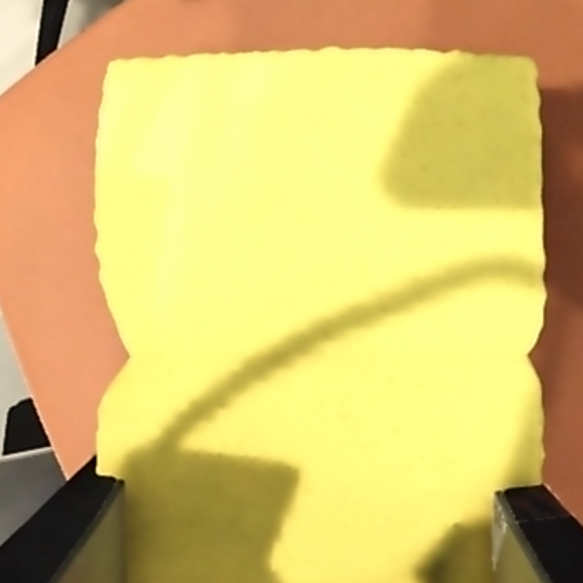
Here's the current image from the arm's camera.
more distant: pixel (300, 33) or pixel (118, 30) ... pixel (118, 30)
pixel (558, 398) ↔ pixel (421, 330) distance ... 3.4 inches
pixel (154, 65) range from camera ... 3.5 inches
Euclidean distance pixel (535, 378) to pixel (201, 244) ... 2.2 inches
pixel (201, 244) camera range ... 3.5 inches
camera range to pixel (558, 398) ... 5.9 inches
